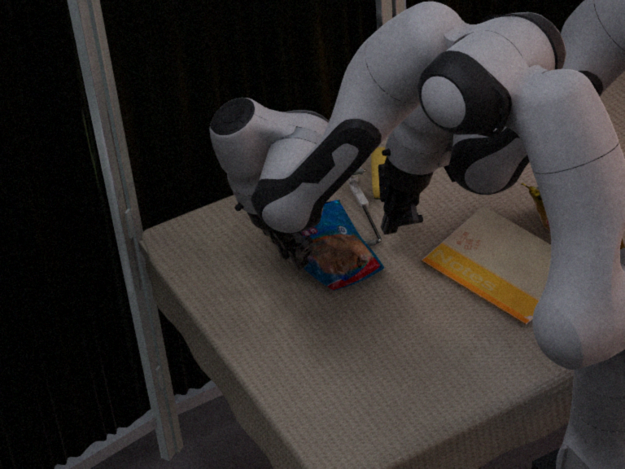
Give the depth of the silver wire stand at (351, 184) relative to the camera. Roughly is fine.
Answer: 2.8m.
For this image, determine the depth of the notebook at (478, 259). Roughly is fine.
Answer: 2.7m.
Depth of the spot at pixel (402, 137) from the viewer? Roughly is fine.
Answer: 2.5m.
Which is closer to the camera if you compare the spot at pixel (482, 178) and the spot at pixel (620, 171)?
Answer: The spot at pixel (620, 171).
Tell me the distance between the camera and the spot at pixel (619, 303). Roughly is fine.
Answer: 2.0m.
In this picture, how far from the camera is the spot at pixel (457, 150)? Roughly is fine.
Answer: 2.4m.
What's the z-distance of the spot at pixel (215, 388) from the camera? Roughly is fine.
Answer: 3.3m.
